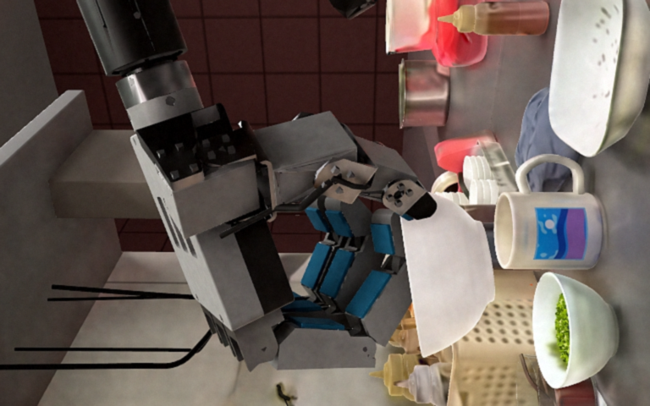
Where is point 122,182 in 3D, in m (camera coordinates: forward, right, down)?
(0.868, -0.294, -0.030)

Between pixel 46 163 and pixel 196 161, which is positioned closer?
pixel 196 161

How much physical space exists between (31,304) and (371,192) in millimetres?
693

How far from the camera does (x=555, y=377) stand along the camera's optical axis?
589 mm

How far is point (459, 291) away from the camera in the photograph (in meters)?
0.34

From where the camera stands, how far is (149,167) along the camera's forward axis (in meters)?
0.35

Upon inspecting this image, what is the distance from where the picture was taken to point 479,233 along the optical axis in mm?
357

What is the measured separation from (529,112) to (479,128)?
1.396ft

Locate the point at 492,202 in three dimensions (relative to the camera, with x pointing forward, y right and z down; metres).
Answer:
(0.881, 0.246, -0.001)

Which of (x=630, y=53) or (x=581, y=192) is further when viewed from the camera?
(x=581, y=192)

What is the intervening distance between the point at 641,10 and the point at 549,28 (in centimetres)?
29.4

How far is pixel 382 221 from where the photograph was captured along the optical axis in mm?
362

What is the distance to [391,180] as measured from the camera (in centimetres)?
30.6

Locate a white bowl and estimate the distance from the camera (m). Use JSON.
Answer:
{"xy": [447, 272], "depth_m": 0.332}

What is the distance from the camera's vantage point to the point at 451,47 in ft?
3.78

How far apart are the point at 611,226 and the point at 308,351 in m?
0.38

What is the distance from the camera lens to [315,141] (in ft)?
0.92

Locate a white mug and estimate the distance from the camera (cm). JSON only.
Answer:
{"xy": [520, 221], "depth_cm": 59.2}

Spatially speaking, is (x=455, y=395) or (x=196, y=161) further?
(x=455, y=395)

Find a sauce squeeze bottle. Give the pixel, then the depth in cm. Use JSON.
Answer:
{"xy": [512, 24], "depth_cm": 75.4}
